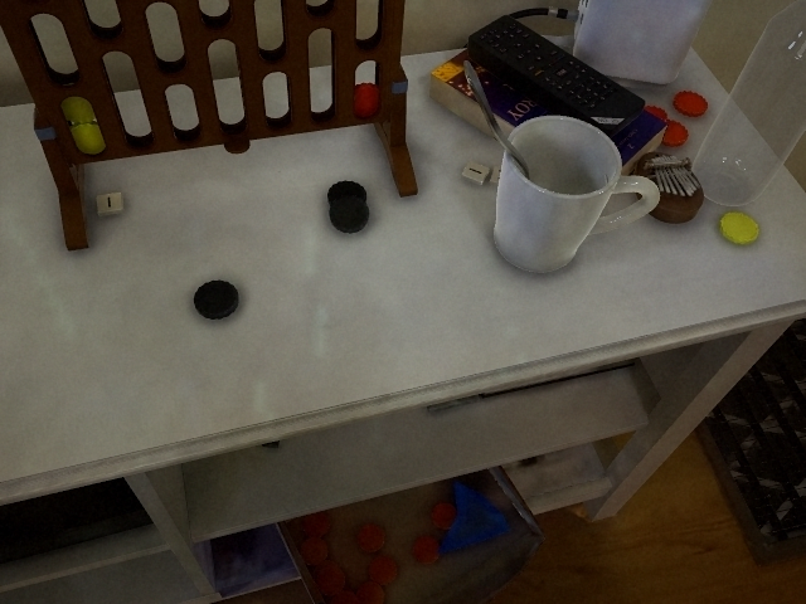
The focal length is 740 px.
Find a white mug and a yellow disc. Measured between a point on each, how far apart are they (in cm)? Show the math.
White mug: pixel (559, 181), depth: about 58.6 cm
Yellow disc: pixel (733, 227), depth: about 61.9 cm
Difference across the image: about 15.6 cm
Depth difference = 61.9 - 58.6 = 3.3 cm
Total distance = sqrt(difference across the image^2 + depth difference^2) = sqrt(15.6^2 + 3.3^2) = 15.9 cm
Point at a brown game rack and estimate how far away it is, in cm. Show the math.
Pixel: (233, 139)
Opposite edges: (34, 125), (406, 100)
Size in the image = sqrt((406 - 34)^2 + (125 - 100)^2) = 373 px
Actual size: about 27.1 cm
Distance from the camera = focal length * actual size / size in the image = 740 * 27.1 / 373 = 53.8 cm
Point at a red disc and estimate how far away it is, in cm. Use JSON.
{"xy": [329, 585], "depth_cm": 85.0}
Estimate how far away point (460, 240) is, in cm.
59.6
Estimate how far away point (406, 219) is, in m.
0.605
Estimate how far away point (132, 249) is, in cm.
56.9
